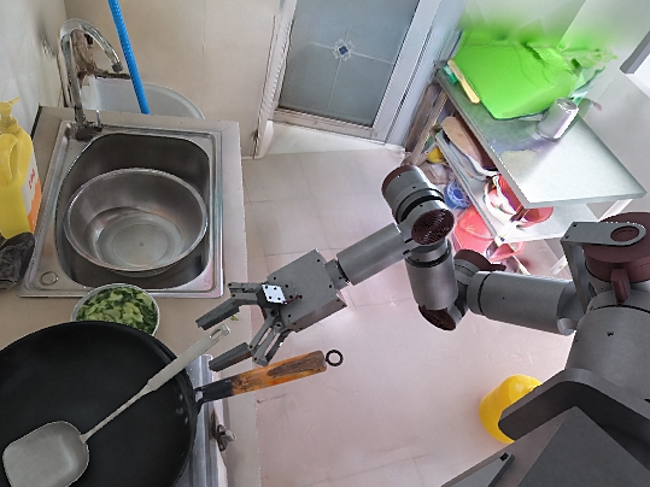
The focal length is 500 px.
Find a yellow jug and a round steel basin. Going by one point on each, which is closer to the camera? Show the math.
Yellow jug: pixel (21, 201), depth ≈ 99.4 cm
Round steel basin: pixel (152, 224), depth ≈ 138.2 cm
Comparison: 99.4 < 138.2
Answer: yellow jug
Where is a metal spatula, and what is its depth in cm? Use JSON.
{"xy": [28, 457], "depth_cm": 70.9}
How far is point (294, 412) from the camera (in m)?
1.67
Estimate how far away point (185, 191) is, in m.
1.36
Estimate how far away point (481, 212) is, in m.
1.98
